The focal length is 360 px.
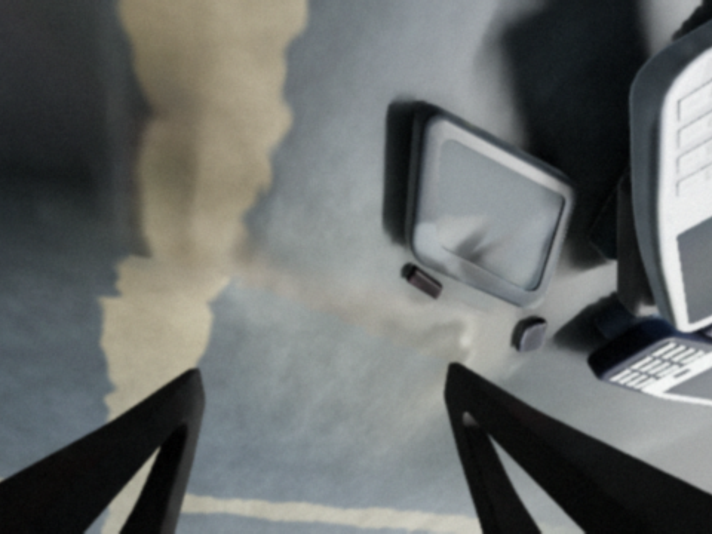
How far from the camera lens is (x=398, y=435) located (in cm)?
32.6

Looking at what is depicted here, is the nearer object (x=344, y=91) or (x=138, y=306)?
(x=344, y=91)

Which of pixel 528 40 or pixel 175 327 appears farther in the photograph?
pixel 175 327

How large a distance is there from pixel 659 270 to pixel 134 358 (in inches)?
11.22

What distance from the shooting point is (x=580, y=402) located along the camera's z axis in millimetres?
312

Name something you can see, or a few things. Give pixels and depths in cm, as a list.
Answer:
- grey rounded slab [465, 193]: 15.6 cm
- candy bar phone [672, 356]: 22.3 cm
- tiny dark block [413, 275]: 19.6 cm

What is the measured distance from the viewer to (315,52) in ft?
0.428

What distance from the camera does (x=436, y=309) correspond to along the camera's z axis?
22.4cm

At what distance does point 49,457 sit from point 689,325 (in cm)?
23.0

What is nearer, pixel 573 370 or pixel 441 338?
pixel 441 338

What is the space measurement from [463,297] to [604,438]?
264 mm

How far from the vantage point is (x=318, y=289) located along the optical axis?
0.205 m

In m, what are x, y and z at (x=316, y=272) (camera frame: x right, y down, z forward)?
(-0.023, 0.003, 0.197)

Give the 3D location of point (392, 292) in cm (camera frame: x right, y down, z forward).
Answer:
(2.0, 1.5, 21.2)

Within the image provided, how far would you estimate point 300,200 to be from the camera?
0.168 metres

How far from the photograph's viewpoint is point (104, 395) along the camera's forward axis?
9.94 inches

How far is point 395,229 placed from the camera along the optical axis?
0.184 m

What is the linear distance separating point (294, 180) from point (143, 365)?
0.575 ft
